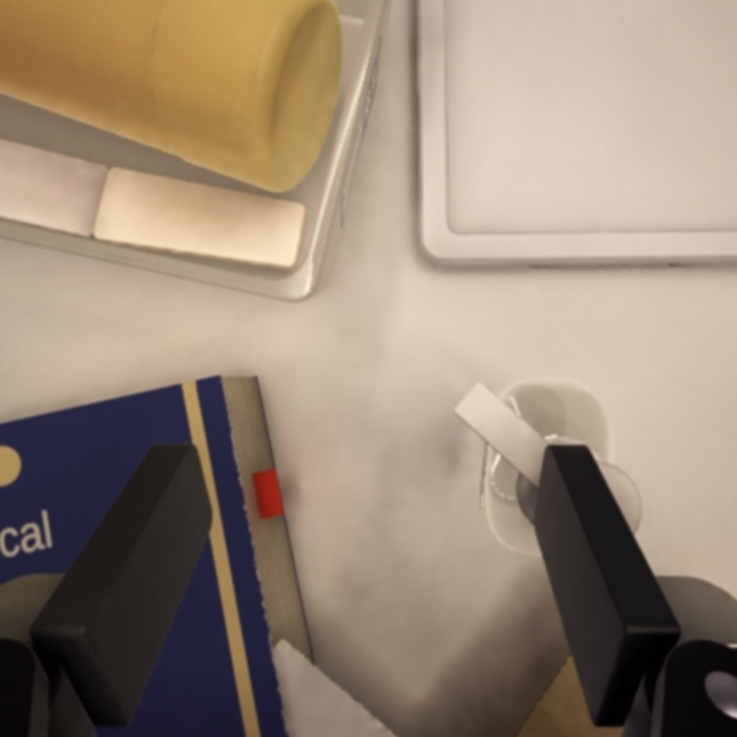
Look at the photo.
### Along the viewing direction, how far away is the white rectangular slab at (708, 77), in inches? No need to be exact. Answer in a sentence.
From where the picture was taken, the white rectangular slab at (708, 77) is about 10in away.

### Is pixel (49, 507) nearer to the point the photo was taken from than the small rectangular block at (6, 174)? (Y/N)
Y

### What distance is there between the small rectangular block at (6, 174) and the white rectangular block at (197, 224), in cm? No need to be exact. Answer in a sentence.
The Euclidean distance from the small rectangular block at (6, 174) to the white rectangular block at (197, 224) measures 12cm.

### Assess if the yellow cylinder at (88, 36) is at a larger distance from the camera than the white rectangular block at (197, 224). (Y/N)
N

